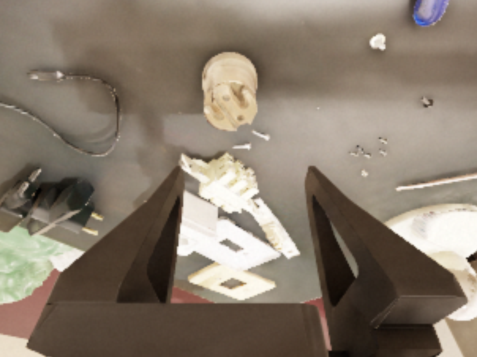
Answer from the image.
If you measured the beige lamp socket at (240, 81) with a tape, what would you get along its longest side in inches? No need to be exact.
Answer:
2
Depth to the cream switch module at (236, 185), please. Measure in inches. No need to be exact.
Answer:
10
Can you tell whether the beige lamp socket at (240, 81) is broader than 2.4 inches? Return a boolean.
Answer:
false
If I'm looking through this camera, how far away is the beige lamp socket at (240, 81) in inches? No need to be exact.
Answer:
7
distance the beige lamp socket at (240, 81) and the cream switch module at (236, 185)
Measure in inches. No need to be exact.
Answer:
4
